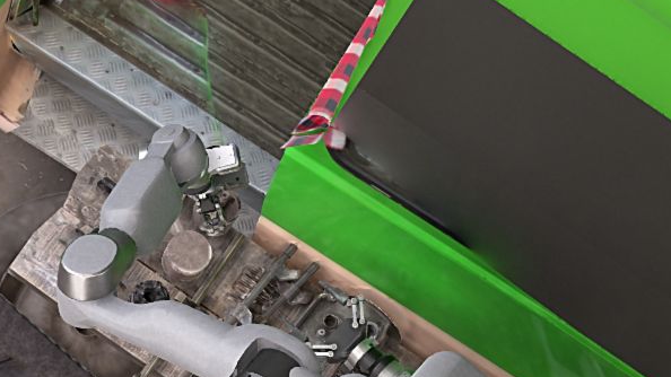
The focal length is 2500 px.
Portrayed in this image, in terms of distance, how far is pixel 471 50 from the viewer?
3670 millimetres

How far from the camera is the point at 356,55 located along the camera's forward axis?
3.794 m

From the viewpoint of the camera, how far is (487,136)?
3808 millimetres

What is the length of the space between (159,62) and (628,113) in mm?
1294

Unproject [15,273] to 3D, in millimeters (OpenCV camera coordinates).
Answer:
(-551, 147, 4309)

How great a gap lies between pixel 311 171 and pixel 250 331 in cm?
51.2

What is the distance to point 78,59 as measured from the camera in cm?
459.5

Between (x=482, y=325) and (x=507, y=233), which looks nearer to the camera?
(x=507, y=233)

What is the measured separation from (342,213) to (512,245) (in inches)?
13.04

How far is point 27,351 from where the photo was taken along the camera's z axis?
4.631 meters

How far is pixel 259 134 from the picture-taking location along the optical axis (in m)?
4.642

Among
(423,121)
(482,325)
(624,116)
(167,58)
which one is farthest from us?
(167,58)

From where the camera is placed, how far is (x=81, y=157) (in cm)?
474.2

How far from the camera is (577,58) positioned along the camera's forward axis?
3.560 meters

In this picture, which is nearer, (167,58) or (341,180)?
(341,180)

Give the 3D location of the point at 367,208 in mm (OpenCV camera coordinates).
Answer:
(53, 33, 4111)

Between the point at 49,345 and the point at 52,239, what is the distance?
0.374 m
